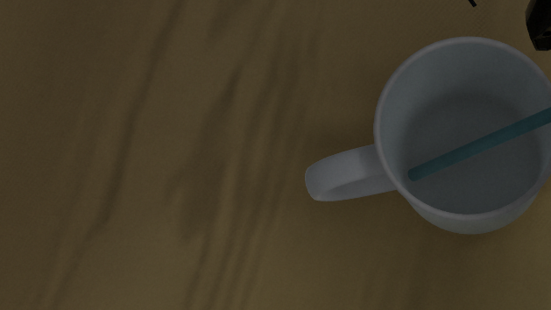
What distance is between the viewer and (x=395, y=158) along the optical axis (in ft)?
3.659

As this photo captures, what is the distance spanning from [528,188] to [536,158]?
0.018 meters

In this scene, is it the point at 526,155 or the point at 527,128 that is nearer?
the point at 527,128

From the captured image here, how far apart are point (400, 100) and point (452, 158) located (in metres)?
0.042

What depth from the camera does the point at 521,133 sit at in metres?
1.063

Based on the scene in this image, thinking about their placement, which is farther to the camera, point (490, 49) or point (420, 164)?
point (420, 164)

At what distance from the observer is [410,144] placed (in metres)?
1.144

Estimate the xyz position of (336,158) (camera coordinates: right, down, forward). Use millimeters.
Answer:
(32, 2, 1076)

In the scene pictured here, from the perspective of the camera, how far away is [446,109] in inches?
45.11

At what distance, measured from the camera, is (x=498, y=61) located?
3.554ft

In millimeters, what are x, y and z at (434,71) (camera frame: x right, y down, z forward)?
(85, -45, 1098)

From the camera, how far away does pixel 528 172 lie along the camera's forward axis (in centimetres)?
113.3

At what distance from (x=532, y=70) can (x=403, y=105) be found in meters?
0.080

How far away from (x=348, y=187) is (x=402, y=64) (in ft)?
0.275

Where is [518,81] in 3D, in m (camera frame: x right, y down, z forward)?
(0.129, -0.039, 1.093)

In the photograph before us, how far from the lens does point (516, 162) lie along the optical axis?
1.135m

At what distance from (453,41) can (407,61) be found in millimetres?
26

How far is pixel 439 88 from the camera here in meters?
1.127

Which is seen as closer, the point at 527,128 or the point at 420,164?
the point at 527,128

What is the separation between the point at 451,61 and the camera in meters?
1.091

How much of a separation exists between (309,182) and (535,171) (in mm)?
133
